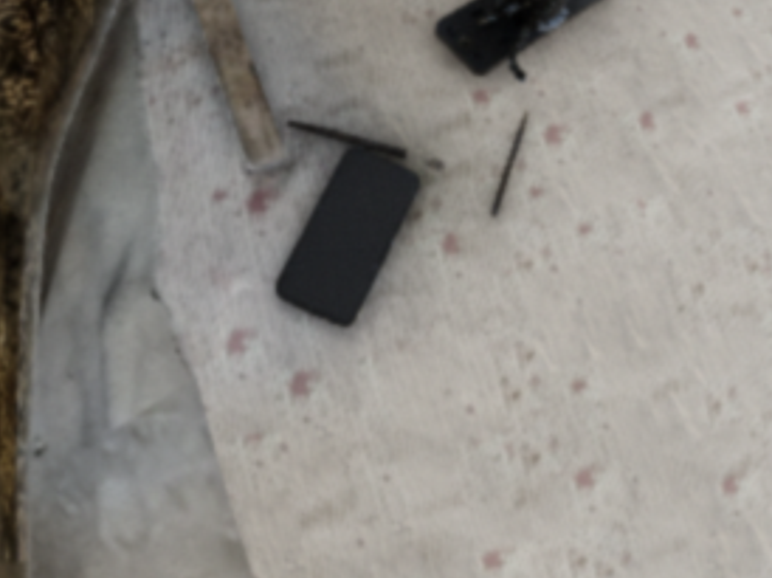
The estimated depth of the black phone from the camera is 58.8cm.
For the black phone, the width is 7.4cm.
